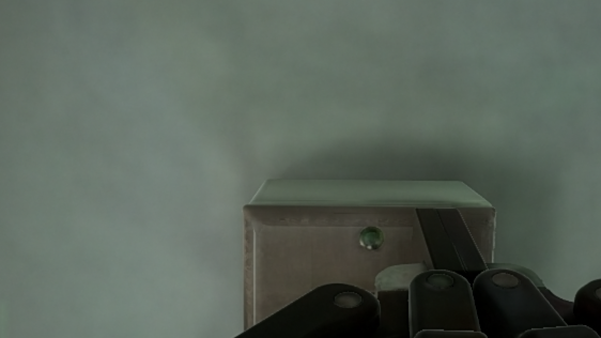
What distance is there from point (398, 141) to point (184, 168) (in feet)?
0.241

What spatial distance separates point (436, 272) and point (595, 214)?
12.4 cm

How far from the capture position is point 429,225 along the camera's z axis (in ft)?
0.504

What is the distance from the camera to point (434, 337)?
100 millimetres

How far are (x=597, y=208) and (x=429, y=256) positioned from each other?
0.112 m

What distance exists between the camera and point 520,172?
0.223 m

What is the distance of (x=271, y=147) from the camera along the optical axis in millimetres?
228

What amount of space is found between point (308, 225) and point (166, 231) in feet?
0.235

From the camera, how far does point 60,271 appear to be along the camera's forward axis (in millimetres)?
238

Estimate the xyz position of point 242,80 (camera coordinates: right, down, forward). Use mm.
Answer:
(-19, -29, 225)

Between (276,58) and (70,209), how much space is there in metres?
0.088

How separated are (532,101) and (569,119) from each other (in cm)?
1.5

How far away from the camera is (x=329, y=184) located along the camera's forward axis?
217 millimetres

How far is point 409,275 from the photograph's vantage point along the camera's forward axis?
138mm

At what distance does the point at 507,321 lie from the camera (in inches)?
4.32

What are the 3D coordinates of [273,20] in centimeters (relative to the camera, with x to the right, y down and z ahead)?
(-0.9, -4.9, 22.2)

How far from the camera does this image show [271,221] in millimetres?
182

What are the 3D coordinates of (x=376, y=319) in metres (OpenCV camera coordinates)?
(0.014, 0.027, 0.116)
